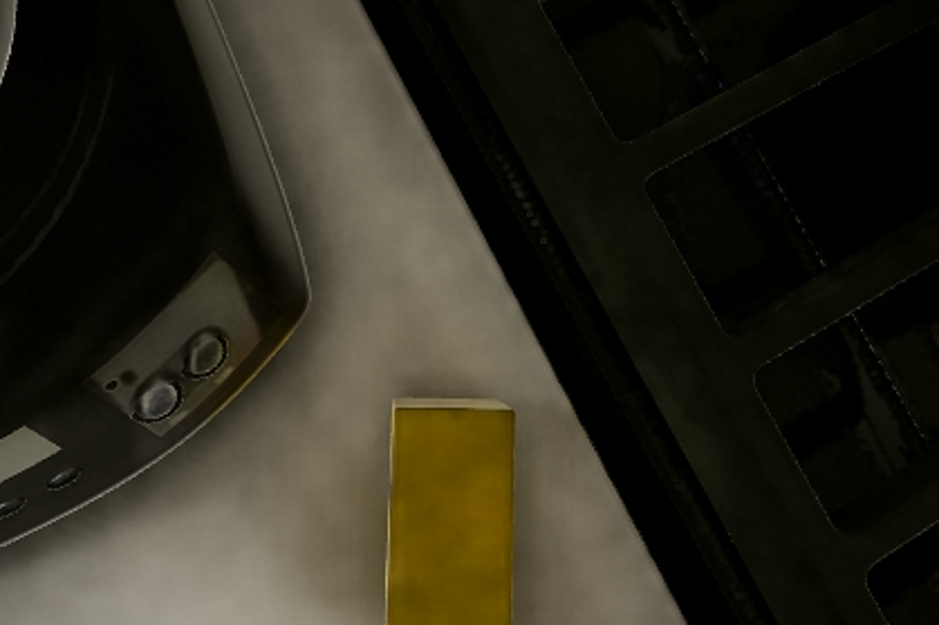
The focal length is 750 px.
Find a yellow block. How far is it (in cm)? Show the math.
Position in the image: (473, 549)
Edges: (388, 521), (513, 524)
Size in pixels = √((513 − 388)² + (524 − 521)²) = 125 px
Actual size ≈ 2.8 cm
Distance = focal length × actual size ÷ size in pixels = 750 × 2.8 ÷ 125 = 16.8 cm
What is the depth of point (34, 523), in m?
0.167
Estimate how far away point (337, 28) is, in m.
0.205
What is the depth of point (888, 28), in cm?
18.2
